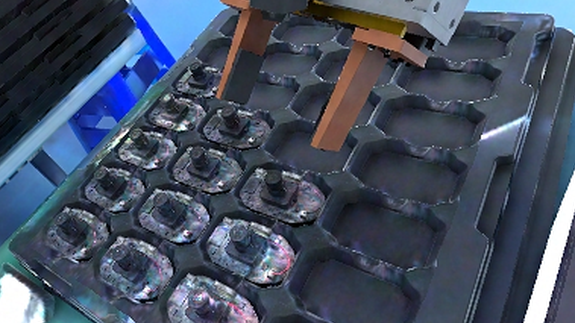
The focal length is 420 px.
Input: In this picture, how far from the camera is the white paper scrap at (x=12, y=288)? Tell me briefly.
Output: Looks like 352mm.
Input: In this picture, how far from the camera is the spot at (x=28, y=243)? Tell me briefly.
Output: Looks like 353mm.
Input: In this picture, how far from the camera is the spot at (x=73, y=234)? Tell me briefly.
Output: Looks like 344mm.
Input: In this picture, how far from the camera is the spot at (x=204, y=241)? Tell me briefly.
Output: Looks like 320mm.
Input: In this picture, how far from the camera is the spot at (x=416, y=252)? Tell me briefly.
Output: Looks like 294mm.
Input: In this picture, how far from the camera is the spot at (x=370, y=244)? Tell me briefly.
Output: Looks like 303mm.
